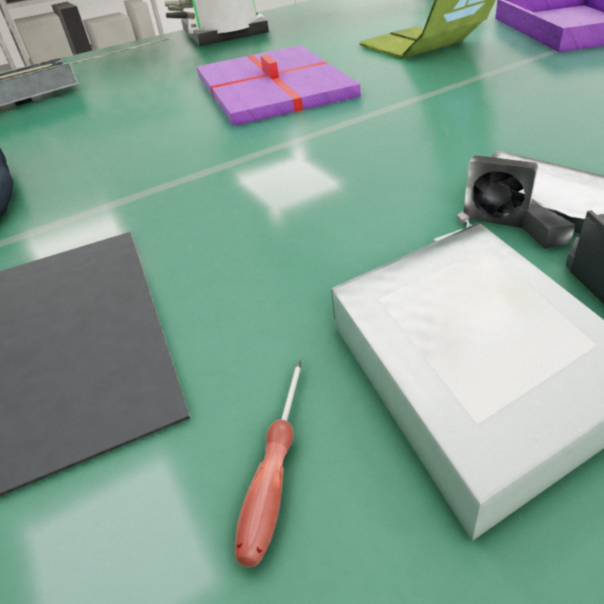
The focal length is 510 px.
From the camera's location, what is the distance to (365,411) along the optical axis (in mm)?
360

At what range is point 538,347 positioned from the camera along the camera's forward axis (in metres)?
0.330

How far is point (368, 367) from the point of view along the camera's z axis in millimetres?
369

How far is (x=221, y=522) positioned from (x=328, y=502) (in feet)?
0.213

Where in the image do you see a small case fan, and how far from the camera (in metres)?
(489,190), 0.494 metres

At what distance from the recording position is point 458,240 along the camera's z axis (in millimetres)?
428

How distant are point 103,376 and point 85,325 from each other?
0.071m

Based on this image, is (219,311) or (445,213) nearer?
(219,311)

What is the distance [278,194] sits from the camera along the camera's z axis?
1.992ft

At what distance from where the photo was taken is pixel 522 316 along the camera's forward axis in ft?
1.155

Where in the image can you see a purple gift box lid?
[232,85]

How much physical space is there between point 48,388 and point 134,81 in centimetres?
80.6

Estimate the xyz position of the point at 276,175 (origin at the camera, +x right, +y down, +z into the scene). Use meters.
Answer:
(-0.031, -0.160, 0.645)

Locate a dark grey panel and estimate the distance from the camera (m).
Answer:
(53, 332), 0.455 m

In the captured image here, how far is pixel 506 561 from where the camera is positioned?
277mm

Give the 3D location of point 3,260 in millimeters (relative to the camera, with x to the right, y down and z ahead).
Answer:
(-323, -46, 563)

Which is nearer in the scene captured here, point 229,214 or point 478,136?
point 229,214

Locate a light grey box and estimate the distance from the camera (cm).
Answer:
(440, 330), 35.1 cm

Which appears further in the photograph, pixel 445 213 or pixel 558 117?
pixel 558 117

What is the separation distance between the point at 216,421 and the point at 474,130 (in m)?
0.533

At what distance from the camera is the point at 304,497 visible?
0.317m
